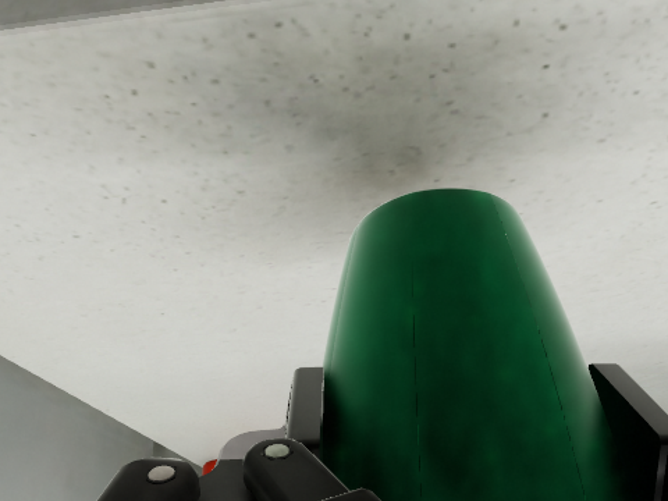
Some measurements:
How far does the spot at pixel (565, 32) lie from the point of view of this shot?
Somewhere near 0.172 metres.

ok so the spot at pixel (569, 174) and the green cup at pixel (443, 279), which one is further away from the camera in this shot
The spot at pixel (569, 174) lies farther out.

The spot at pixel (280, 196) is less than 0.6 metres from camera, true?
yes

Camera-to-spot at pixel (7, 213) range?
Approximately 0.248 metres.

Could you estimate how much farther the spot at pixel (3, 401) is from the camera than the spot at pixel (373, 77)?
About 0.303 metres further away.

how far is the spot at pixel (625, 163) from the green cup at pixel (443, 279) in real life
Roughly 0.112 metres in a straight line.

